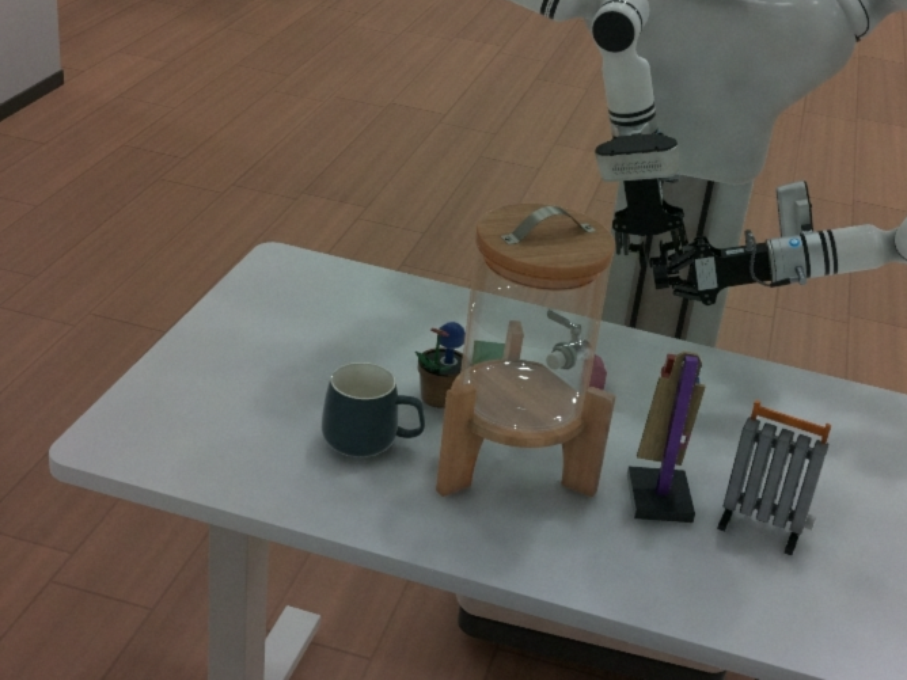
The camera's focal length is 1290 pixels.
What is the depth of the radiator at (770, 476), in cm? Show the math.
Physical size ≈ 9.5 cm
Edge pixels: (733, 467), (815, 488)
Size in pixels = √((815 − 733)² + (488 − 467)²) = 85 px
Distance from the camera = focal length × physical size ÷ size in pixels = 1290 × 9.5 ÷ 85 = 144.2 cm
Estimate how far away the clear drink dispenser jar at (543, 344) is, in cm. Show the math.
Physical size ≈ 14.5 cm
Edge pixels: (465, 332), (594, 353)
Size in pixels = √((594 − 465)² + (353 − 332)²) = 131 px
Distance from the camera = focal length × physical size ÷ size in pixels = 1290 × 14.5 ÷ 131 = 142.8 cm
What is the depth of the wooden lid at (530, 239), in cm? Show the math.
Physical size ≈ 15.0 cm
Edge pixels: (475, 232), (613, 251)
Size in pixels = √((613 − 475)² + (251 − 232)²) = 139 px
Distance from the camera = focal length × physical size ÷ size in pixels = 1290 × 15.0 ÷ 139 = 139.2 cm
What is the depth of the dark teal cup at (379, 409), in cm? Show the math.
Physical size ≈ 11.8 cm
Edge pixels: (323, 409), (423, 409)
Size in pixels = 423 − 323 = 100 px
Distance from the camera = focal length × physical size ÷ size in pixels = 1290 × 11.8 ÷ 100 = 152.2 cm
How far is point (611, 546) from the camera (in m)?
1.457
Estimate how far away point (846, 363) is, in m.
3.328
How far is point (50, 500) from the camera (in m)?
2.505
